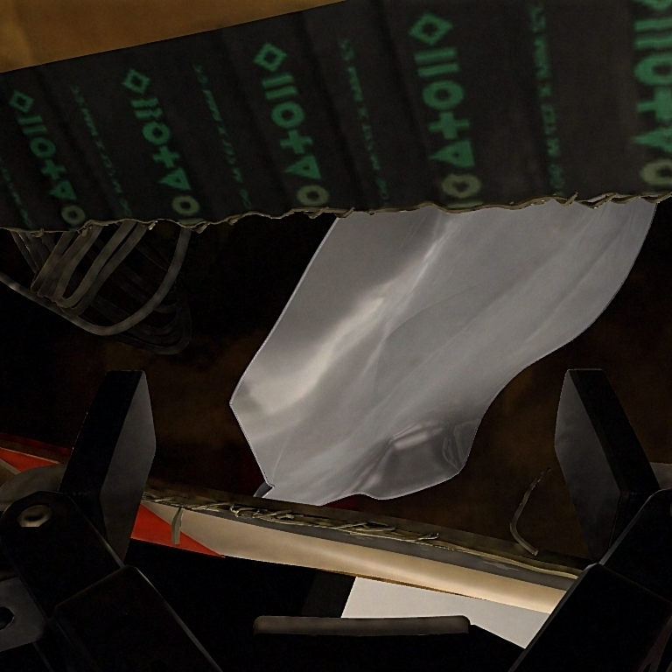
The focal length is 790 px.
> How much more depth does the grey coil seen at <44, 284> have than pixel <606, 53>?
It's 17.4 cm farther away.
> Please compare pixel <86, 298> and pixel <332, 3> and say which is nearer to the camera.
Pixel <332, 3> is nearer.
> Need depth of pixel <32, 90> from the camera.
Somewhere near 16.5 cm.
> what depth is pixel <100, 450> at
Maybe 13.8 cm.
> Depth reading at pixel <598, 34>?
About 11.1 cm from the camera.
> How far back from the lens is pixel <661, 512>?
The depth is 12.1 cm.
> How far are pixel <100, 450> and pixel <598, 34> from each other?
Somewhere around 10.3 cm.
